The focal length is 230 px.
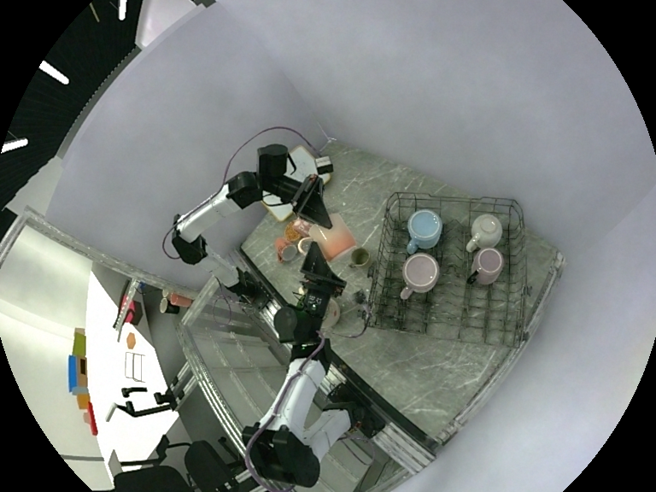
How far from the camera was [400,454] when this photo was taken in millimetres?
476

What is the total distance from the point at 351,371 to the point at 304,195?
547 millimetres

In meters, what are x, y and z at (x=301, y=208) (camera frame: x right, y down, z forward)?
(-0.059, -0.082, 0.511)

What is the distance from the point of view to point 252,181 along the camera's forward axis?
1.706 feet

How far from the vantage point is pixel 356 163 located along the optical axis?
986 millimetres

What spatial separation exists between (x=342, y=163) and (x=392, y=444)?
110.2cm

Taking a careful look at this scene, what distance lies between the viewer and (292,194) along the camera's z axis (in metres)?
0.53

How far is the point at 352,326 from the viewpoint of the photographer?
2.350ft

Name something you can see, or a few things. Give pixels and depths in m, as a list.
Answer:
- purple cup (486, 268): 0.522 m
- terracotta orange mug (287, 251): 0.945 m
- peach cup (332, 241): 0.516 m
- cream white mug (483, 236): 0.559 m
- grey wire dish rack (523, 336): 0.417 m
- small olive green cup (360, 254): 0.793 m

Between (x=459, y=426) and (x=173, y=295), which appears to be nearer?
(x=459, y=426)

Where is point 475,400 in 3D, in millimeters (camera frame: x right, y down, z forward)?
(421, 441, 475)

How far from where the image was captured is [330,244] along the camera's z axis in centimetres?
51.7

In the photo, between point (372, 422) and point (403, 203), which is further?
point (403, 203)

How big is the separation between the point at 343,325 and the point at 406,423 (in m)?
0.38

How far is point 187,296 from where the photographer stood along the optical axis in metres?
1.04

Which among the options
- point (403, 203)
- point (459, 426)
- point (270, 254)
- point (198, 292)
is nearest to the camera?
point (459, 426)

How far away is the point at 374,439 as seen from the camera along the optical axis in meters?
0.53

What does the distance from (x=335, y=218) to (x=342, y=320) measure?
1.212 feet
